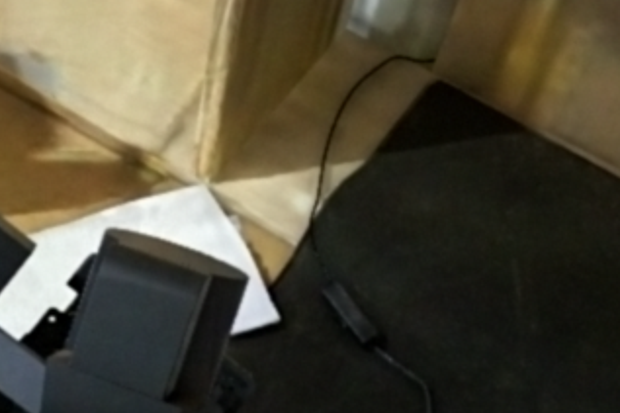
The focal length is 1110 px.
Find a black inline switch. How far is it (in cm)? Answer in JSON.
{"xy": [339, 300], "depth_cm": 85.7}
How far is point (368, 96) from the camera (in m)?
1.000
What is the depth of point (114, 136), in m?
0.946
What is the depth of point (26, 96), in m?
0.976
